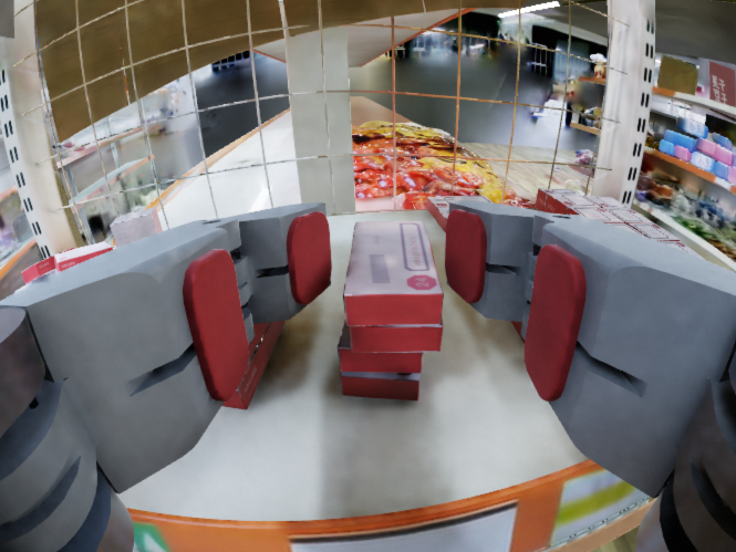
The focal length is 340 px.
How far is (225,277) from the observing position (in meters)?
0.07

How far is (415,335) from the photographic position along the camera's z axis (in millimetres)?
127

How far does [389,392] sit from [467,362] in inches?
1.88

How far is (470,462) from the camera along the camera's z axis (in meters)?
0.12

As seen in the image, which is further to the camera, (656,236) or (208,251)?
(656,236)

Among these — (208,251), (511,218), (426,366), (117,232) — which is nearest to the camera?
(208,251)

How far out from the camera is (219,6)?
23.2 cm

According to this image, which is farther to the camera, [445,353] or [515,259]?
[445,353]

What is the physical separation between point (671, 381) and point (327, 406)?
137 millimetres

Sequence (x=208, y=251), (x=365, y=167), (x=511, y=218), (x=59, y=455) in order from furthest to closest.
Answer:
(x=365, y=167)
(x=511, y=218)
(x=208, y=251)
(x=59, y=455)

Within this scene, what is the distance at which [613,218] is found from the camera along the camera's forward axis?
278 millimetres

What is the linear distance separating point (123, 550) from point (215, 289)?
0.05 metres

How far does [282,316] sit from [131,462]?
7.0 centimetres

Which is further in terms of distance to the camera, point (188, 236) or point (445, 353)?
point (445, 353)

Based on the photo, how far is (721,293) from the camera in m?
0.03

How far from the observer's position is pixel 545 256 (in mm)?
64

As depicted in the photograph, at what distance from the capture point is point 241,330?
0.251 ft

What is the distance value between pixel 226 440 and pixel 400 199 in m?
0.39

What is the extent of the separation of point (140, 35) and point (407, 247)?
0.35m

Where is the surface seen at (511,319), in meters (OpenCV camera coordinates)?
(0.046, 0.014, 0.103)

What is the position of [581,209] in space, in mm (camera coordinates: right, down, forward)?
(216, -70, 295)

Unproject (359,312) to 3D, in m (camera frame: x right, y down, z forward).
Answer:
(-0.003, 0.013, 0.122)

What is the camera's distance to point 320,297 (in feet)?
0.73
